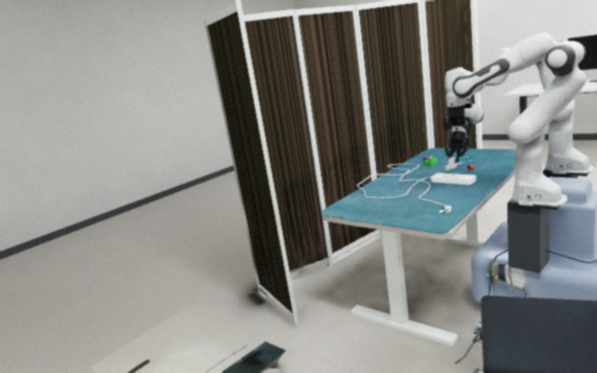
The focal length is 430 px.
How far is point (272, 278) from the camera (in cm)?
263.4
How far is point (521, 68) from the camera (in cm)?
184.6
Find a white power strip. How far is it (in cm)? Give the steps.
Position in the image: (448, 180)
Edges: (430, 177), (475, 180)
Span in the image = √((475 − 430)² + (180 − 177)²) = 45 px
Real span ≈ 24.2 cm
Depth = focal length × real span ÷ span in the image = 430 × 24.2 ÷ 45 = 231.2 cm
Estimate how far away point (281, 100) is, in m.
2.742
